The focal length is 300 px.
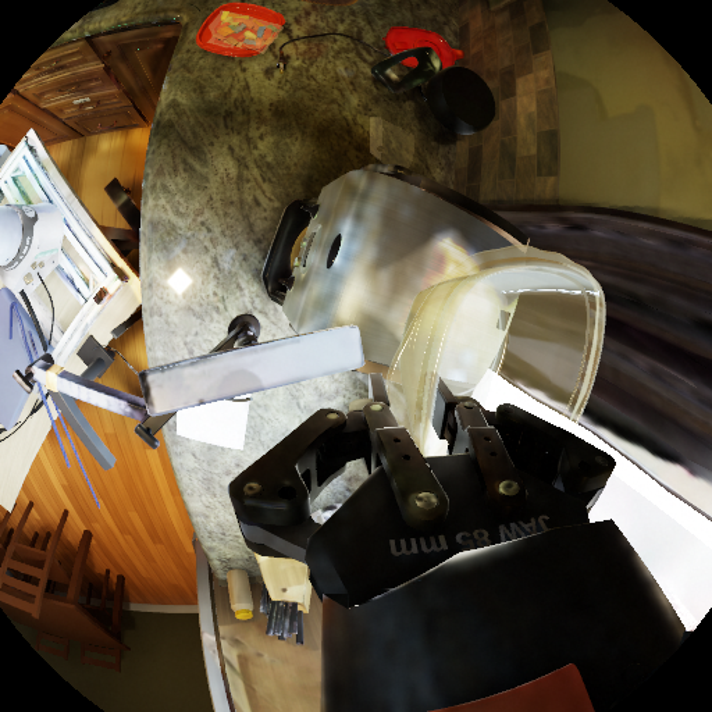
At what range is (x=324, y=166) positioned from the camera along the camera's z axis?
1.617 ft

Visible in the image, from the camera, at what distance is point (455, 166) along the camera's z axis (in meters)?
0.58

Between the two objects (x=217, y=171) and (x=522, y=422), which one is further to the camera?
(x=217, y=171)

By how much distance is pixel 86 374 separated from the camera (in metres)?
0.45

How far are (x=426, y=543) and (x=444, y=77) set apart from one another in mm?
541

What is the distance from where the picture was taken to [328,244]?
24.0cm

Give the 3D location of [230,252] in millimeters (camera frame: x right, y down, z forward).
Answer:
(-229, -189, 492)

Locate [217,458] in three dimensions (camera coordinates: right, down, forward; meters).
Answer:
(-0.324, 0.239, 0.624)

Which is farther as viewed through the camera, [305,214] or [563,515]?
[305,214]

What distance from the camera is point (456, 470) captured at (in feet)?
0.28

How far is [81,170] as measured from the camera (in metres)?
0.81

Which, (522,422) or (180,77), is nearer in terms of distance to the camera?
(522,422)

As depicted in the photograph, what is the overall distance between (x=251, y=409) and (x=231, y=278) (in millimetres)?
279

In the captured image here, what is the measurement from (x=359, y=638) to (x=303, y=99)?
2.207 feet

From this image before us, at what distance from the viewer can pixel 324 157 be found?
1.595ft

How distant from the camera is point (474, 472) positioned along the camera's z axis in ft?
0.28

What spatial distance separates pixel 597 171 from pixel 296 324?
0.49 m
